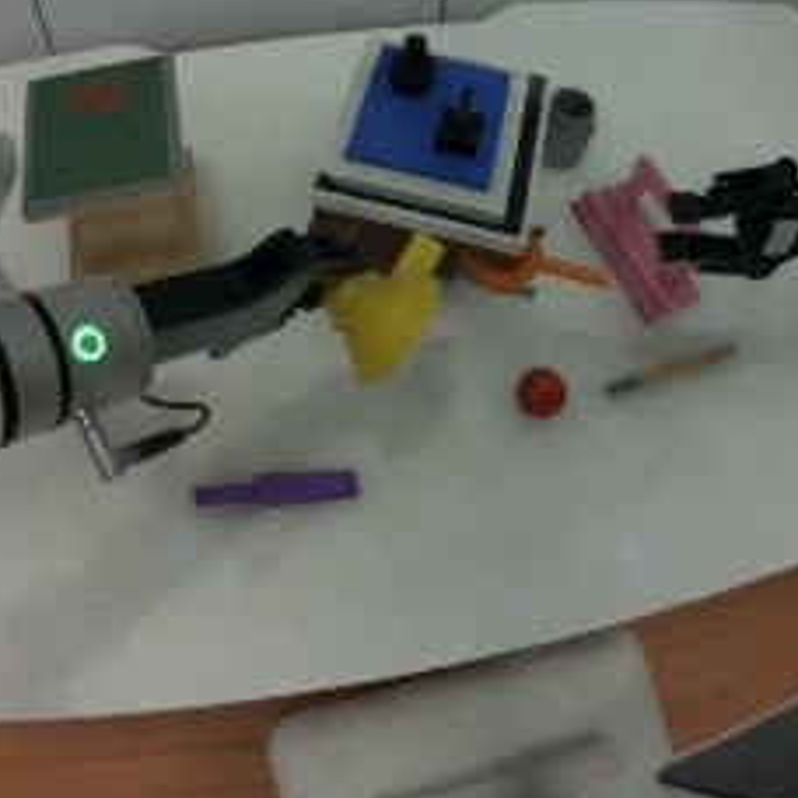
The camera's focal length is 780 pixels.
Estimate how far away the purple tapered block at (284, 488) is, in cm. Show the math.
Actual span ~ 11.4 cm
Endpoints: (192, 494), (356, 485)
Span in pixels = sqrt((356 - 192)**2 + (494 - 485)**2) = 164 px
Distance from the camera = focal length * actual span / span in pixels = 780 * 11.4 / 164 = 54.2 cm
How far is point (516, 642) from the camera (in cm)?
49.8
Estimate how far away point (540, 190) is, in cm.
66.3
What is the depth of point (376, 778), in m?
0.81
